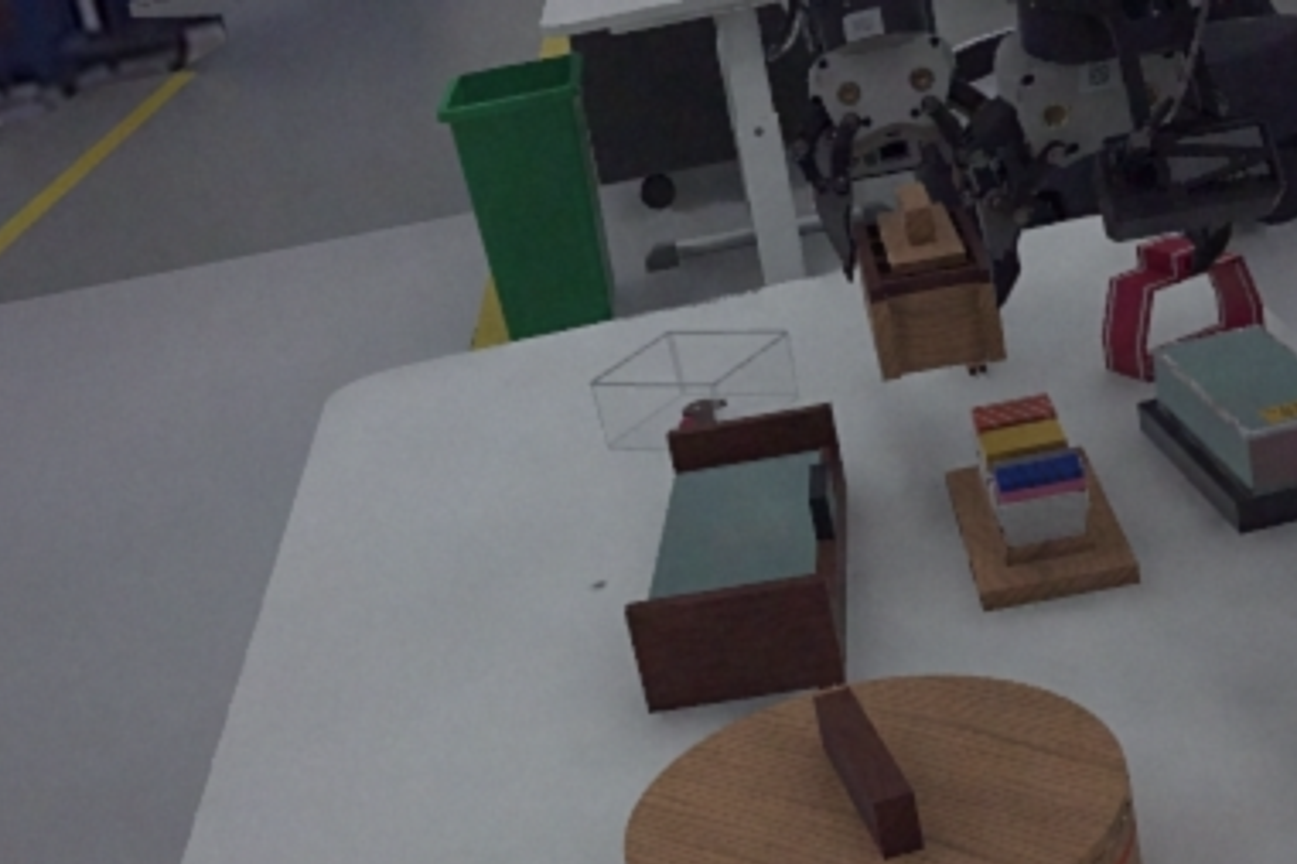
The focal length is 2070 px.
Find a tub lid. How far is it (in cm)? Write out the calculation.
Position in the image: (885, 834)
Edges: (625, 860), (1129, 776)
Size in the image = √((1129 − 625)² + (860 − 776)²) = 511 px
Actual size ≈ 17.4 cm
Distance = focal length × actual size ÷ size in the image = 2070 × 17.4 ÷ 511 = 70.5 cm
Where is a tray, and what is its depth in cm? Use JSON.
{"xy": [1158, 425], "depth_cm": 106.2}
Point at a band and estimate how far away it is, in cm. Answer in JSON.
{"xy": [1138, 285], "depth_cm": 115.9}
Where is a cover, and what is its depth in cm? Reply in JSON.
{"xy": [1213, 401], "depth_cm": 99.4}
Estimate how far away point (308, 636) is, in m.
1.069
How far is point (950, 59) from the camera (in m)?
1.097
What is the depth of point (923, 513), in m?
1.058
